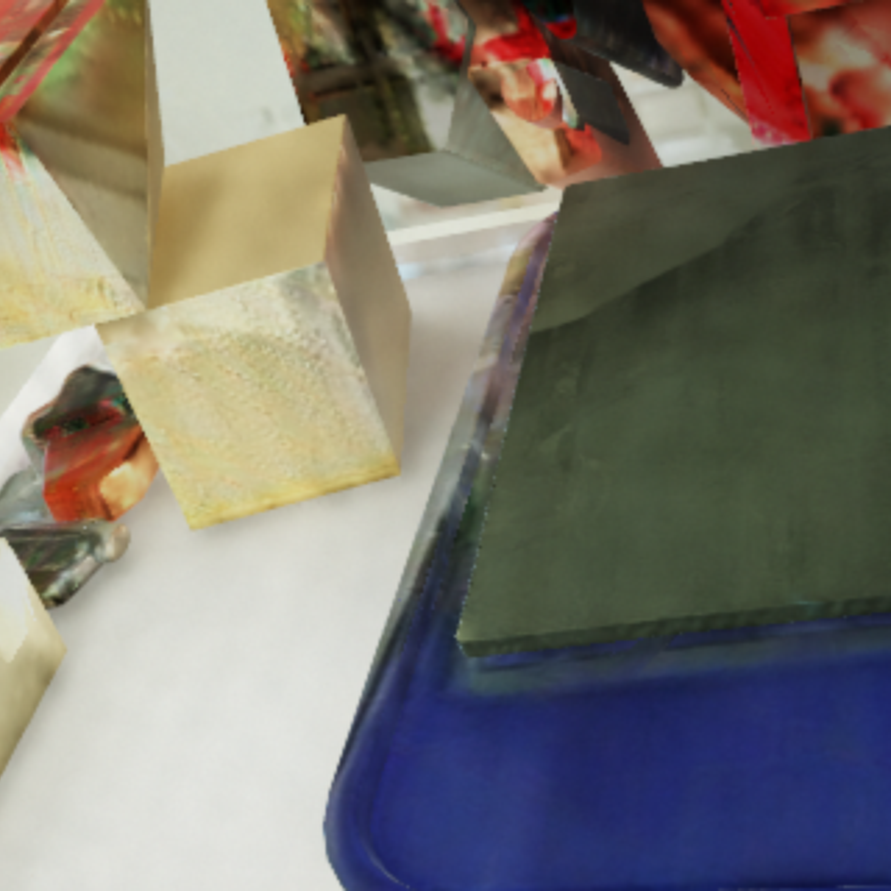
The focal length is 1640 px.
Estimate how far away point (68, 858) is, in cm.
56.4
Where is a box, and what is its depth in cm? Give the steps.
Position in the image: (65, 199)
Opposite edges: (26, 55), (26, 342)
Span in pixels = 342 - 55 = 287 px
True span: about 11.0 cm
Distance = focal length * true span / span in pixels = 1640 * 11.0 / 287 = 62.9 cm
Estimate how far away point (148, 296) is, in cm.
64.9
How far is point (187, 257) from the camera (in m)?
0.67
